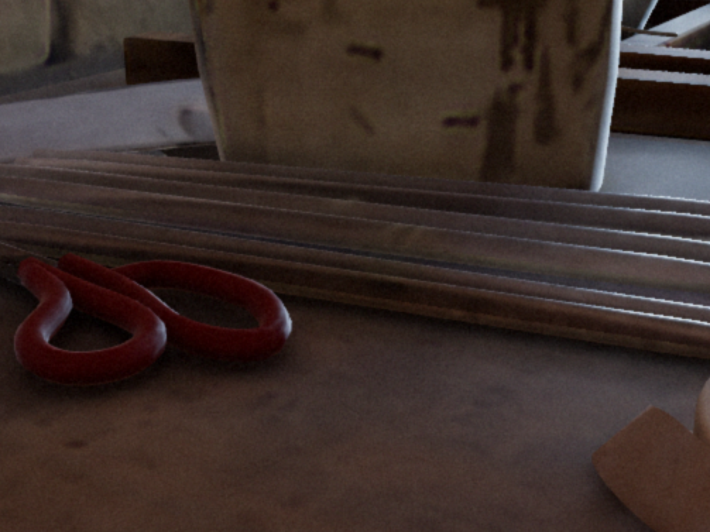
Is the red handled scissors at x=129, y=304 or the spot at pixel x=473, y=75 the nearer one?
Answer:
The red handled scissors at x=129, y=304.
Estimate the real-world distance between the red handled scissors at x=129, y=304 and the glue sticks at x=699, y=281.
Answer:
Approx. 17.3 cm.
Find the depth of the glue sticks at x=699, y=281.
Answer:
Approx. 39.8 cm.
